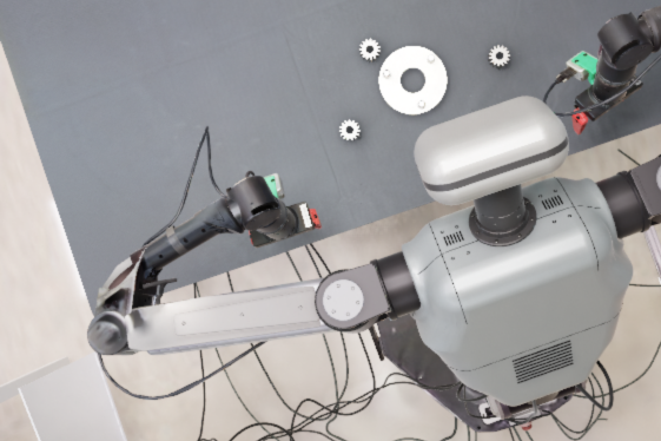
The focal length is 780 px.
[INFO] the silver carrier plate @ <427, 63> real width: 14 cm
[INFO] the silver carrier plate @ <427, 63> camera depth: 157 cm
